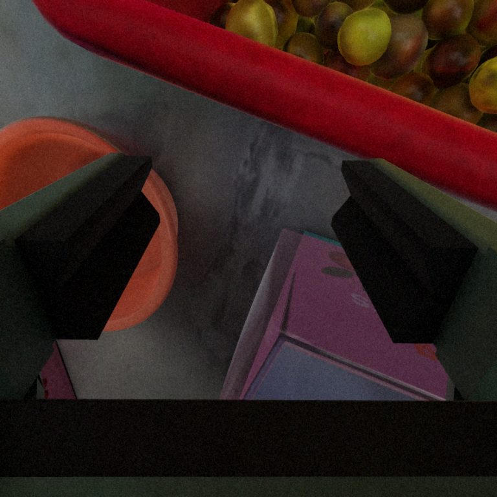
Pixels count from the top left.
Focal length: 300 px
**What forward advance puts the fingertips level with the jujube at pixel [375, 26] in cm? No need to be exact. Format: JSON**
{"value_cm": 13}

**How much farther forward along the tool axis is pixel [173, 26] than the fingertips in cm? No need to be exact. Format: JSON**
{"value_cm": 5}

**Which vertical way does the arm shift, in its camera's picture, to aim straight at the jujube at pixel [375, 26]? Format: JSON**
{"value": "up"}

**If the end effector wanted to touch pixel [90, 22], how should it shift along each of its own axes in cm? No need to be exact. Format: JSON Count right and down and forward as positive.**
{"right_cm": -6, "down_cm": -5, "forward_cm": 6}

**If the gripper were to line up with the jujube at pixel [375, 26], would it shift left or right? Format: JSON**
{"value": "right"}

**Fingertips: closer than 7 centimeters to pixel [256, 17]? Format: JSON**
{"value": false}

**how far sideways is pixel [173, 26] from the tool tip
In cm, please. No need to be exact. Format: JSON Positive means right.**
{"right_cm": -3}

